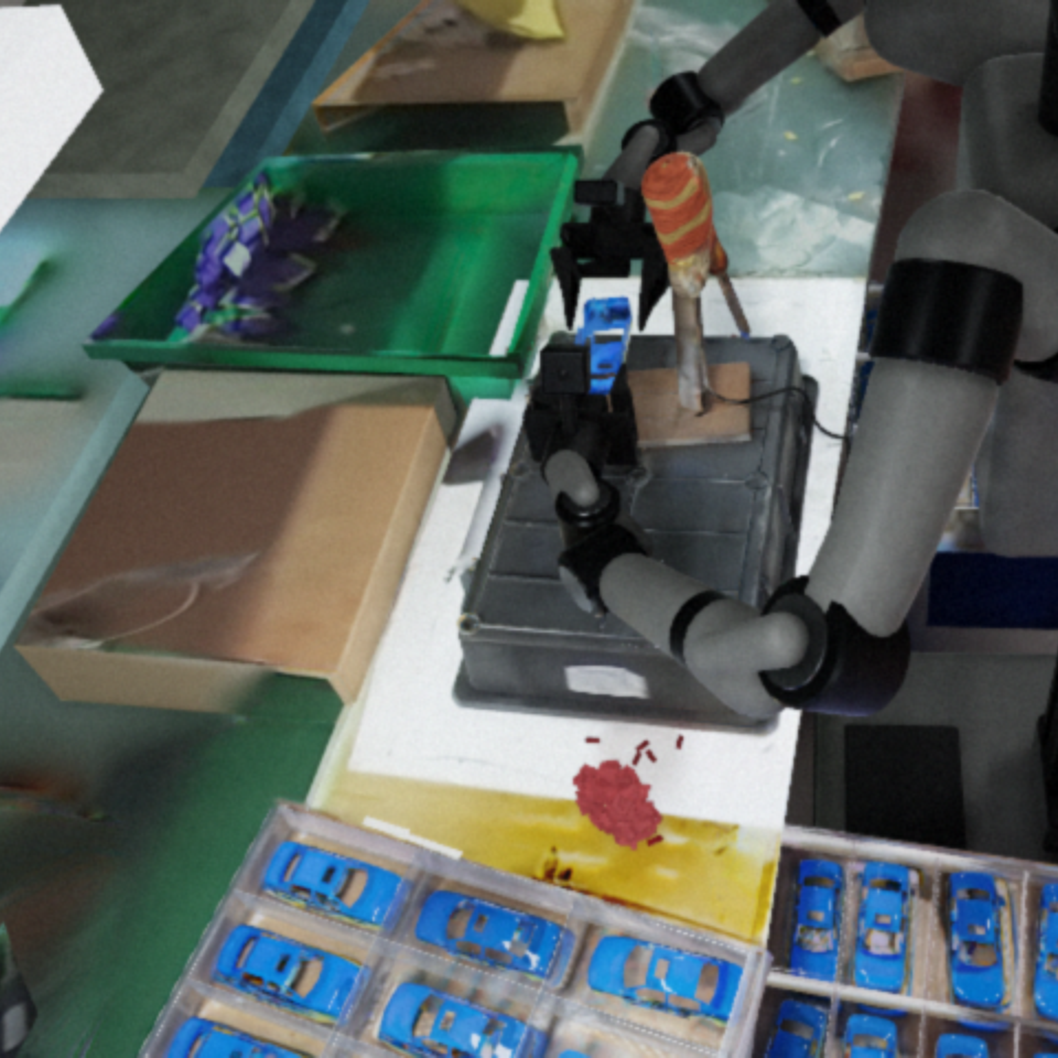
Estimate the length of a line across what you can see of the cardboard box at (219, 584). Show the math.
True size ≈ 41.7 cm
Edges: (171, 709), (303, 368)
Size in the image = sqrt((303 - 171)^2 + (709 - 368)^2) = 366 px
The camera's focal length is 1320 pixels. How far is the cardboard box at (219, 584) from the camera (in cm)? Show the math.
Distance = focal length * true size / size in the image = 1320 * 41.7 / 366 = 150.4 cm
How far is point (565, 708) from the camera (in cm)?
123.0
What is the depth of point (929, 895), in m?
1.312
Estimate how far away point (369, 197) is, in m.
1.772
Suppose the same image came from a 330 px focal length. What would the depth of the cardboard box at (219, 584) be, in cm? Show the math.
Distance = focal length * true size / size in the image = 330 * 41.7 / 366 = 37.6 cm
